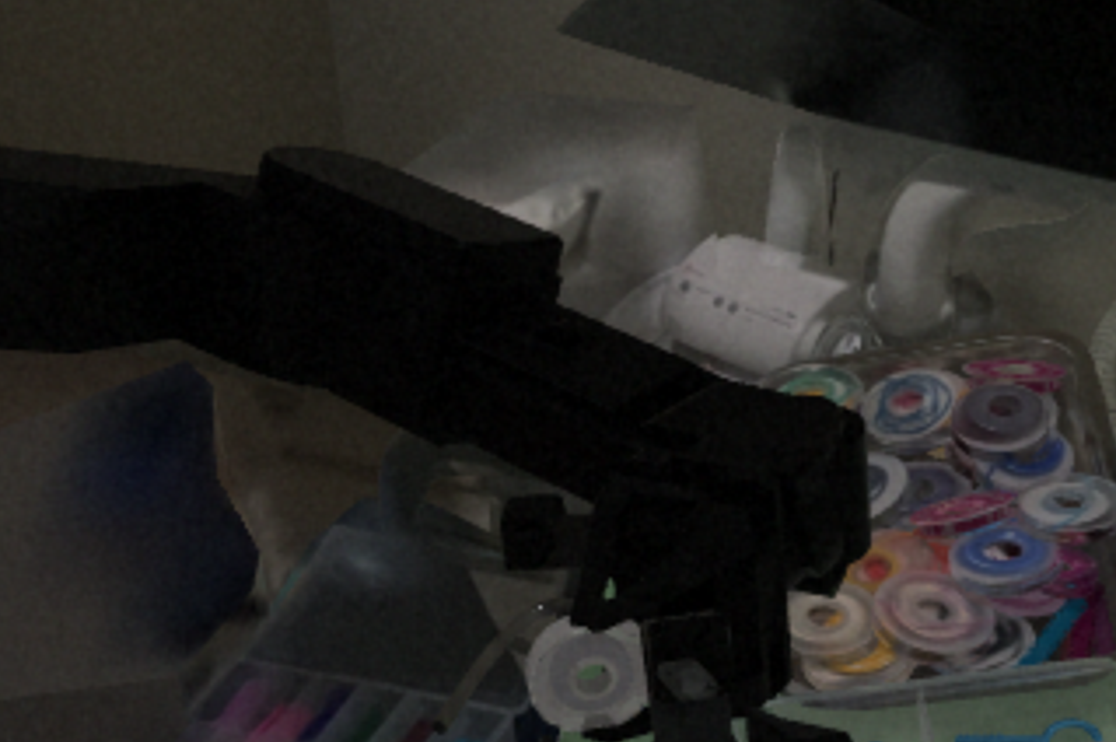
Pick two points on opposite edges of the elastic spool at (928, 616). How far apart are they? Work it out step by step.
Actual size ≈ 5.9 cm
Endpoints: (875, 599), (993, 638)
Size in pixels = √((993 - 875)² + (638 - 599)²) = 124 px
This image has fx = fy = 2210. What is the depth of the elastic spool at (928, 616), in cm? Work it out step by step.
Distance from the camera = focal length · actual size / size in pixels = 2210 · 5.9 / 124 = 105.2 cm
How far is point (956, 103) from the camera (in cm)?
152.2
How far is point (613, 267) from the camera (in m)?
1.798
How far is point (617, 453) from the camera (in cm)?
99.3
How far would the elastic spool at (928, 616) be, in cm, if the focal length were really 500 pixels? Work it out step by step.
Distance from the camera = focal length · actual size / size in pixels = 500 · 5.9 / 124 = 23.8 cm
